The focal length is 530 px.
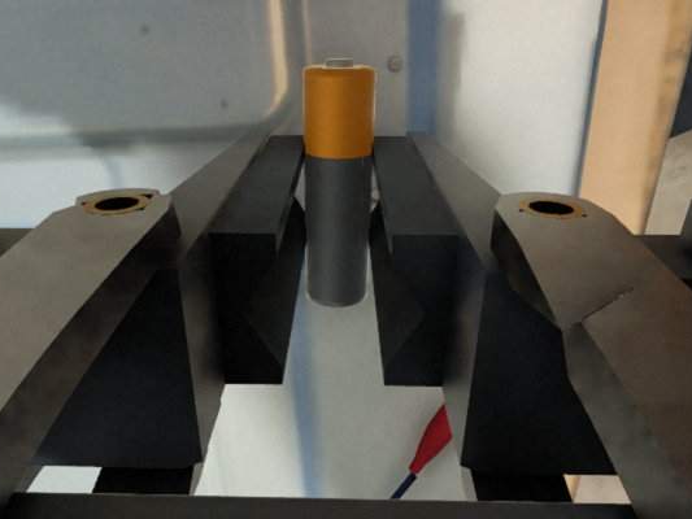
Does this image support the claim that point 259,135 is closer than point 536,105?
Yes

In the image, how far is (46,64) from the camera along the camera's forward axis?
0.415ft

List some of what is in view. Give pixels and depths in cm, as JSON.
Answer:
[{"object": "red alligator clip", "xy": [435, 443], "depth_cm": 16.7}]

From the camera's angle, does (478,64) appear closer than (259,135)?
No

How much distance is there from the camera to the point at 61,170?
141mm

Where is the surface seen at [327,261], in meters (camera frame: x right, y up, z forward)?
(-0.004, 0.000, 0.109)

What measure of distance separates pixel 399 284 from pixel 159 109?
87mm

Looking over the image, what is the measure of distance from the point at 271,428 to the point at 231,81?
113 millimetres

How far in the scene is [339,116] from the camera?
0.316 ft

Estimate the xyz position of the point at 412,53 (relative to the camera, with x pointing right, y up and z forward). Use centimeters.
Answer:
(1.6, 5.0, 12.7)

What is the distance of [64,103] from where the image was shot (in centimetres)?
13.1

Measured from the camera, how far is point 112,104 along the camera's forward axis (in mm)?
131

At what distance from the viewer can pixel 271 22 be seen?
123 mm

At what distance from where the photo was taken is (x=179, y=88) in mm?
129

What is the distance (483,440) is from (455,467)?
5.39 inches

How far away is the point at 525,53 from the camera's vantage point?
12.4 cm

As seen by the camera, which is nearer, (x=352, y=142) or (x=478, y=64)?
(x=352, y=142)
